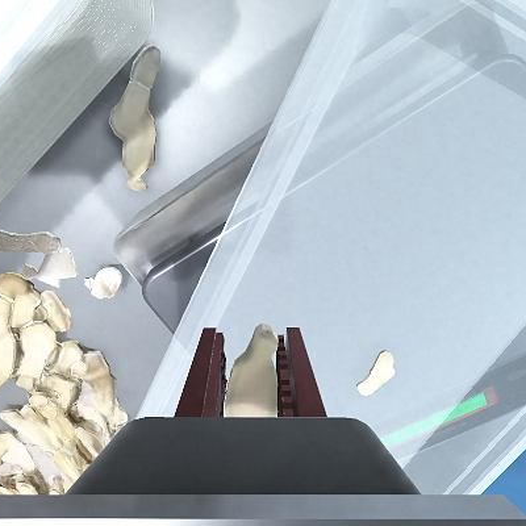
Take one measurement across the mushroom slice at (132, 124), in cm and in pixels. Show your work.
True span ~ 7.3 cm
Opposite edges: (129, 187), (136, 57)
Span in the image = sqrt((136 - 129)**2 + (187 - 57)**2) = 130 px
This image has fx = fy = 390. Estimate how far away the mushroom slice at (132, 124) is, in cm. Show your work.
Depth = focal length * true span / span in the image = 390 * 7.3 / 130 = 21.9 cm
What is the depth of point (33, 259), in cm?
26.7
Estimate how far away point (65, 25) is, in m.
0.119
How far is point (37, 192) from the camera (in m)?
0.250
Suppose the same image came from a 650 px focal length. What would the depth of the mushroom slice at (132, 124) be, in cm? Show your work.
Depth = focal length * true span / span in the image = 650 * 7.3 / 130 = 36.5 cm
